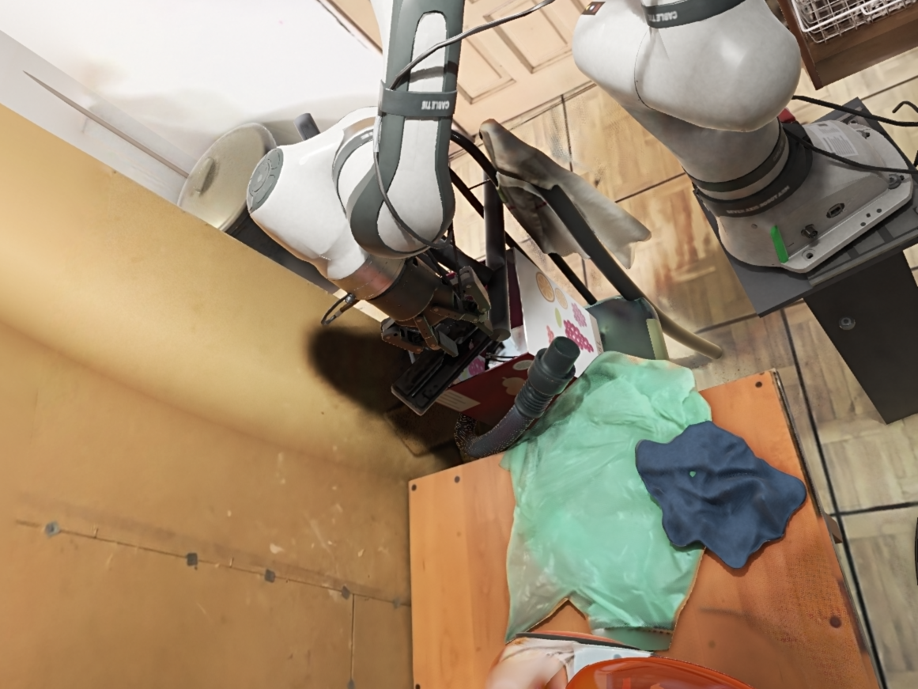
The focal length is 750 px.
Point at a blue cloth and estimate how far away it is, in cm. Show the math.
Location: (736, 513)
Opposite edges: (638, 441), (775, 540)
Size in pixels = √((775 - 638)² + (540 - 441)²) = 169 px
Real size ≈ 19.1 cm
Depth = focal length × real size / size in pixels = 750 × 19.1 / 169 = 84.8 cm
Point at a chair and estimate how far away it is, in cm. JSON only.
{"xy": [632, 321], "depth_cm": 131.3}
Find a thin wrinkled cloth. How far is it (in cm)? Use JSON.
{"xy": [519, 191], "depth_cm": 116.8}
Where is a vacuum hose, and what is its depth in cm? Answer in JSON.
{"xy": [539, 390], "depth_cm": 98.9}
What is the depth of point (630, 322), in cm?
131.5
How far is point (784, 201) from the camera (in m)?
0.876
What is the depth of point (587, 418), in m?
1.048
